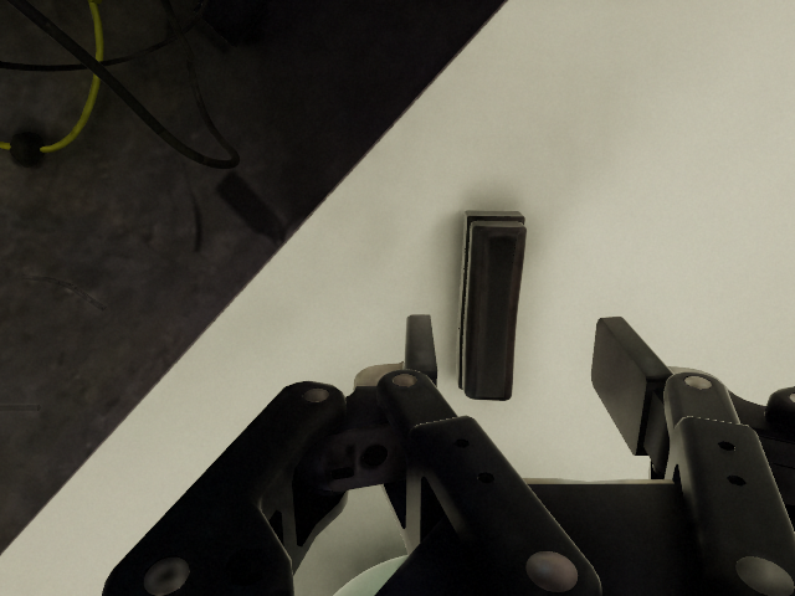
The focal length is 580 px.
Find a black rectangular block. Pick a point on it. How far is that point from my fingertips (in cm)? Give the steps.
Where the fingertips would meet: pixel (509, 342), depth ≈ 17.0 cm
Black rectangular block: pixel (496, 334), depth ≈ 19.9 cm
Forward = object depth - fingertip depth = 19.9 - 17.0 = 2.9 cm
Right of the fingertips ≈ 0.1 cm
Down from the fingertips ≈ 0.0 cm
Distance = sqrt(forward^2 + right^2 + down^2) = sqrt(2.9^2 + 0.1^2 + 0.0^2) = 2.9 cm
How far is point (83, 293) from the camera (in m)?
1.036
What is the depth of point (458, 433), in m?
0.096
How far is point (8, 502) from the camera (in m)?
1.204
